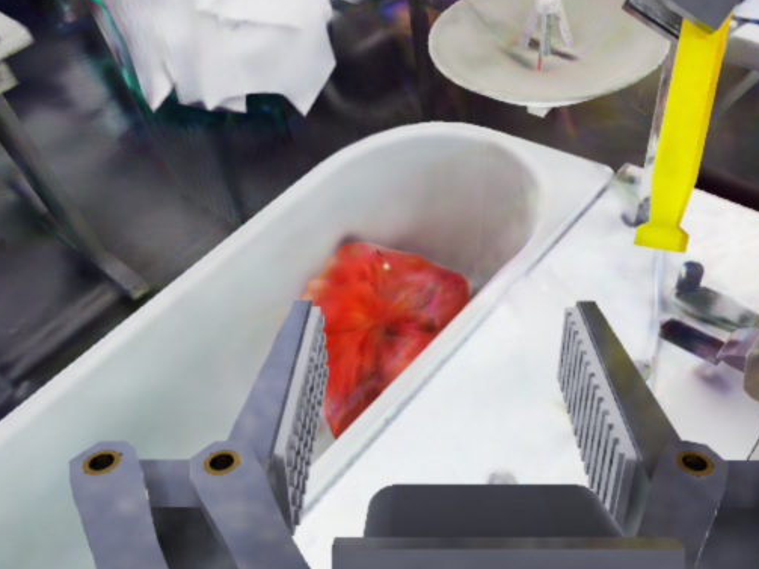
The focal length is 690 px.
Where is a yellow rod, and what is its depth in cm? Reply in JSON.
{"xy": [685, 113], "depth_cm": 18.1}
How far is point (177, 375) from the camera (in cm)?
80.7
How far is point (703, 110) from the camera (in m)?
0.181
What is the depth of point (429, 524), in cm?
6.0
